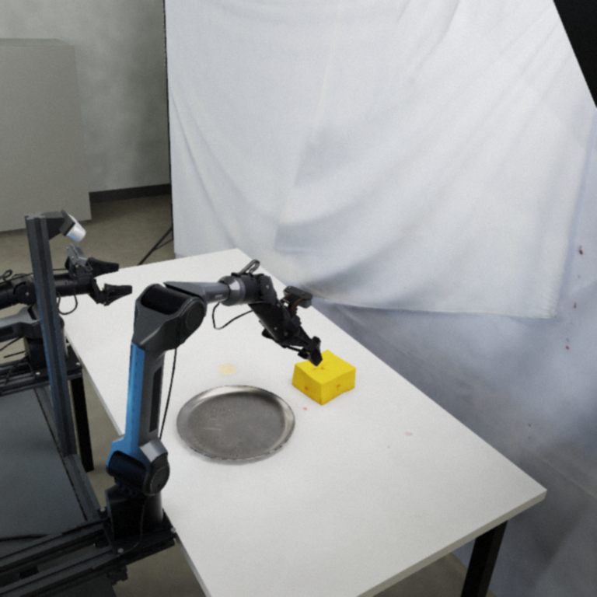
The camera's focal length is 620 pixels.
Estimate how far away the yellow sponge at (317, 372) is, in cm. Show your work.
True size: about 13.1 cm
Edge pixels: (301, 362), (346, 391)
Apparent size = sqrt((346 - 301)^2 + (391 - 362)^2) = 54 px
Depth = focal length * true size / apparent size = 620 * 13.1 / 54 = 150.4 cm
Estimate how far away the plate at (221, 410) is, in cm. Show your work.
True size: about 26.4 cm
Edge pixels: (176, 422), (295, 422)
Apparent size = 295 - 176 = 119 px
Depth = focal length * true size / apparent size = 620 * 26.4 / 119 = 137.5 cm
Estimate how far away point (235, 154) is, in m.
2.782
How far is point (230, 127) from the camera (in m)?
2.770
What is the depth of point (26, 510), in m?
1.163
